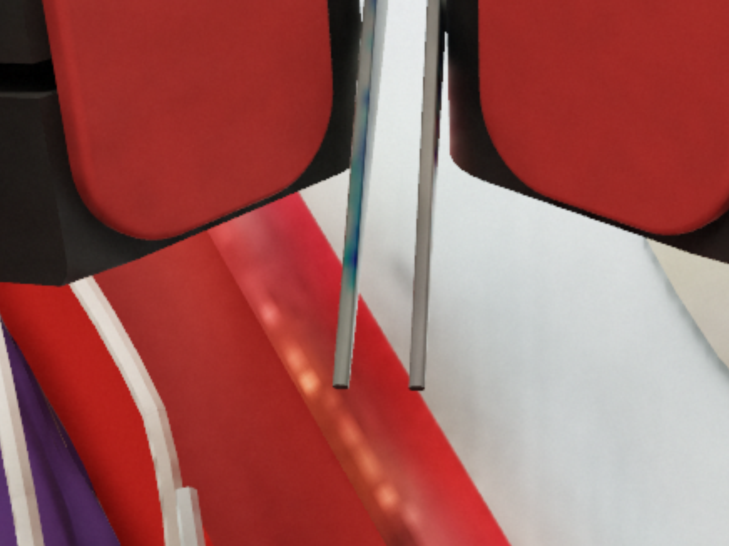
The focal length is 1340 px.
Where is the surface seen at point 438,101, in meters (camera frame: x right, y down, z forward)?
(0.007, -0.017, 0.133)

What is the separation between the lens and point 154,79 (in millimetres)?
117

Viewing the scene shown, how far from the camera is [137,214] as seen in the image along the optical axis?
120 millimetres

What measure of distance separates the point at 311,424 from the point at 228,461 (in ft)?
0.24

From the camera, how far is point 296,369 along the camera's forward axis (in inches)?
7.81

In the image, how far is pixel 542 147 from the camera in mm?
126

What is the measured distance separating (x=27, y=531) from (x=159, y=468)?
24 millimetres

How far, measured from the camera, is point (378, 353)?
19.8 cm

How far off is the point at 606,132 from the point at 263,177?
0.03 metres

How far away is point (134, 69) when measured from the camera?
116 mm

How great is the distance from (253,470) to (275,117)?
0.430 feet

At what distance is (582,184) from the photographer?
0.406ft

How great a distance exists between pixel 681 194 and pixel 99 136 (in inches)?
1.96

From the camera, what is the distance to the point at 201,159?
0.12 m

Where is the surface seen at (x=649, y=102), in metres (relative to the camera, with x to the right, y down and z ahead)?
(0.024, -0.015, 0.115)

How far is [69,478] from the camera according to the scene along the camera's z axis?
310mm

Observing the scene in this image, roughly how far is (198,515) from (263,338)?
1.55 inches

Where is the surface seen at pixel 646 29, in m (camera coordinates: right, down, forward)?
(0.024, -0.020, 0.113)
